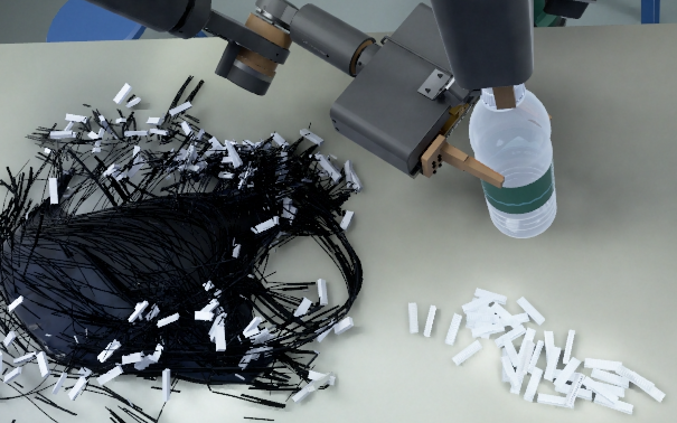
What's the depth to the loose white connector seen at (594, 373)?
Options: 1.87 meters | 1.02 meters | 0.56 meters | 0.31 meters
0.56 meters
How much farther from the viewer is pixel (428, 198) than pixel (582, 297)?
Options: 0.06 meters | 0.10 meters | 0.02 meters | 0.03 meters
0.10 meters
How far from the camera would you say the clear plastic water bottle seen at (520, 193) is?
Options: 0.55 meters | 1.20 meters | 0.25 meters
0.55 meters
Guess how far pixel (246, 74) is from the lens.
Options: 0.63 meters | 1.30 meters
0.63 meters
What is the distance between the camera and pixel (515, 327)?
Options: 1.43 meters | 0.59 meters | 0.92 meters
0.59 meters
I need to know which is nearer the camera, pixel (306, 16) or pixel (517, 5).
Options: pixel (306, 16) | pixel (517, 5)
pixel (517, 5)
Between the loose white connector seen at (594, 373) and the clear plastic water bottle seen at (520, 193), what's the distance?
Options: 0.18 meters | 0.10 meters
0.18 meters
